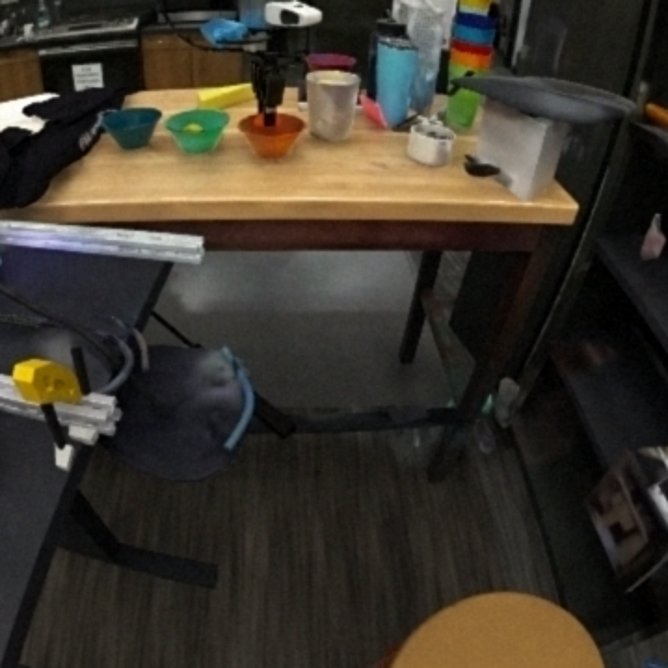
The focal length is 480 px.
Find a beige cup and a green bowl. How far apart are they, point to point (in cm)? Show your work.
Beige cup: at (322, 112), depth ≈ 86.5 cm
Green bowl: at (201, 140), depth ≈ 82.2 cm
Offset across the image ≈ 22.5 cm
Depth offset = 86.5 - 82.2 = 4.3 cm
Total distance = √(offset across the image² + depth offset²) = √(22.5² + 4.3²) = 22.9 cm
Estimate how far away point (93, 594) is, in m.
1.045
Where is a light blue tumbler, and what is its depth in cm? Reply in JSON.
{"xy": [400, 62], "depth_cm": 90.6}
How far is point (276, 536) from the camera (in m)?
1.248
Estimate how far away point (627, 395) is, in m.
1.147
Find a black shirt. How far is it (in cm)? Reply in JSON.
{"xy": [6, 179], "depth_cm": 73.0}
